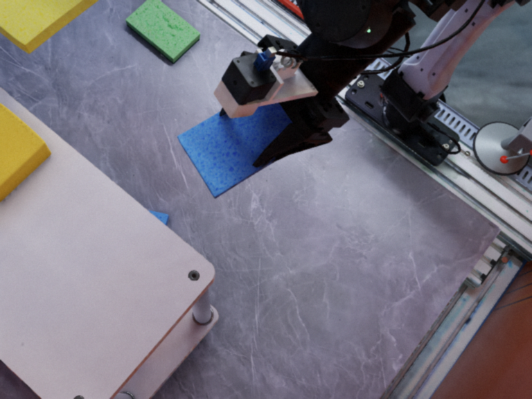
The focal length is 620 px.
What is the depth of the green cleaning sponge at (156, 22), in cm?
111.6
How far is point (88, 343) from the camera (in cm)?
59.2
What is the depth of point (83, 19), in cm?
109.9
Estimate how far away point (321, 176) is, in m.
1.033
